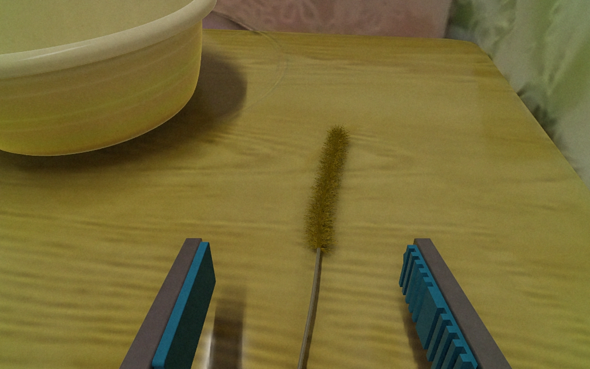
Depth of the spot at (158, 85) from the viewer (centimetres)? Round it. Return JSON.
=> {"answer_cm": 21}
distance from the spot at (353, 4) to the tube brush located at (318, 234) (centimetres)? Round it. Return JSON.
=> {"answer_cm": 32}
how far away is the spot at (161, 291) from the spot at (580, 39)
(in centimetres) Round it. Return JSON.
=> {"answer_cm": 31}
Work out how far the tube brush located at (318, 234) is from the camera's viewpoint. (in centimetres) Round it. Return JSON.
=> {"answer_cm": 16}
For this image, determine the depth of the spot at (353, 4). (in centimetres) Round it. Return JSON.
=> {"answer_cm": 37}
please estimate depth for the spot at (161, 291)
(in centimetres) Round it. Return JSON.
=> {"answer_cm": 9}
Please tell me whether the spot at (120, 113) or the spot at (565, 51) is farther from the camera. Return JSON.
=> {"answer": "spot at (565, 51)"}
the depth at the spot at (101, 51) (centimetres)? Round it. Return JSON.
=> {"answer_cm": 16}
